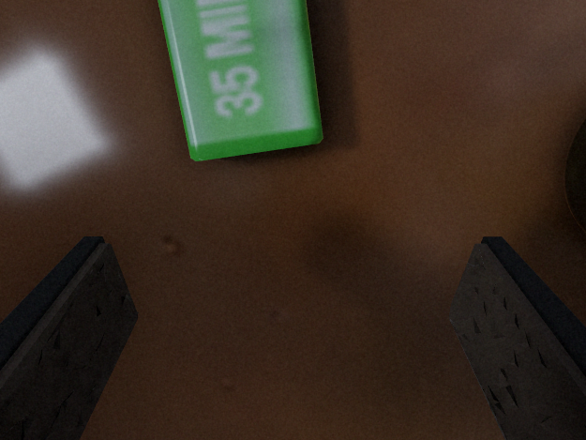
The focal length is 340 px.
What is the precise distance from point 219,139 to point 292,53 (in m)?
0.036

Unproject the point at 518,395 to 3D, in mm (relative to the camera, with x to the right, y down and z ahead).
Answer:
(40, 31, 60)

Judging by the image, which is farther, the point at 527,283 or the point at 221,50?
the point at 221,50

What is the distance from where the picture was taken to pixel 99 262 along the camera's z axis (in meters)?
0.072

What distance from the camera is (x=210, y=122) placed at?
4.52 inches

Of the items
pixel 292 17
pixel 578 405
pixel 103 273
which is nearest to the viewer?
pixel 578 405

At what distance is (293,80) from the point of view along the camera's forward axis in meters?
0.111

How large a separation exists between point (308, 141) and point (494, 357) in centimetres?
8.0

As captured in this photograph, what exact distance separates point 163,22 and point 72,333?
0.096 meters

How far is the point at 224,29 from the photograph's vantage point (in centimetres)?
10.9

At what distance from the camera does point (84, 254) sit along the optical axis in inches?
2.79

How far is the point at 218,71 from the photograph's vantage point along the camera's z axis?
4.38 inches

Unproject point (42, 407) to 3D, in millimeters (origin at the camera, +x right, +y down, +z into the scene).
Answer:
(-40, 30, 55)

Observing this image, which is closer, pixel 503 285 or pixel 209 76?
pixel 503 285

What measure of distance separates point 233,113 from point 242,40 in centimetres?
2.3

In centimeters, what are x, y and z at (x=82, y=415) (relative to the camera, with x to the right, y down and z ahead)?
(-4.0, 3.7, 6.5)

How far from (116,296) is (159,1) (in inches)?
3.60

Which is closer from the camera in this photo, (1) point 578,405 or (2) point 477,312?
(1) point 578,405

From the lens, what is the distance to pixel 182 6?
0.107 meters

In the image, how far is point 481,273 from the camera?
7.2cm

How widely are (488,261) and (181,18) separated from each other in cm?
11.1

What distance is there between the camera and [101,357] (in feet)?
0.237

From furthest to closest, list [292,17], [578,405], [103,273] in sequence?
[292,17] → [103,273] → [578,405]
